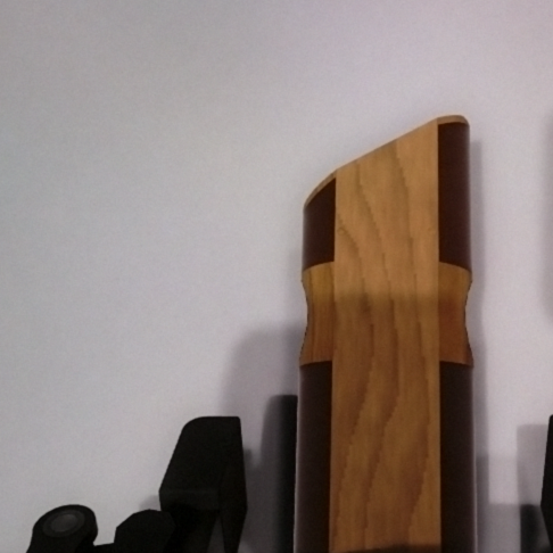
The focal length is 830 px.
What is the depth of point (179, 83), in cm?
17.2
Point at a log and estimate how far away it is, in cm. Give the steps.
Pixel: (372, 318)
Endpoints: (299, 363), (473, 363)
Apparent size = 473 - 299 = 174 px
True size ~ 2.8 cm
Depth = focal length * true size / apparent size = 830 * 2.8 / 174 = 13.4 cm
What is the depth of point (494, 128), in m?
0.17
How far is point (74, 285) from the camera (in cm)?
16.4
